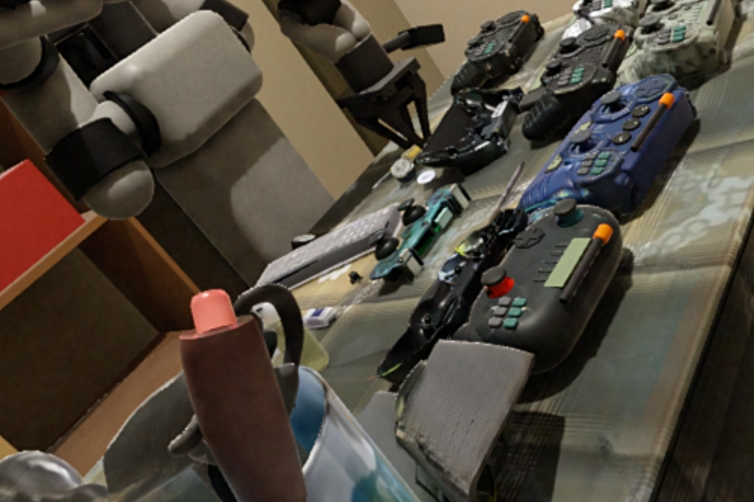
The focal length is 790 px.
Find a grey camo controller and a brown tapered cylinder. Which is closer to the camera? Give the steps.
Grey camo controller: at (685, 26), depth ≈ 67.9 cm
Brown tapered cylinder: at (260, 424), depth ≈ 22.5 cm
Comparison: 22.5 < 67.9
Answer: brown tapered cylinder
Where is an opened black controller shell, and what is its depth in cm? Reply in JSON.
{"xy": [478, 122], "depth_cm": 87.6}
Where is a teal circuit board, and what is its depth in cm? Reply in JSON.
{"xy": [385, 269], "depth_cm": 67.0}
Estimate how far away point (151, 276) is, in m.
1.962
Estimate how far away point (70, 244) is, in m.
1.717
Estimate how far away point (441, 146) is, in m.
0.827
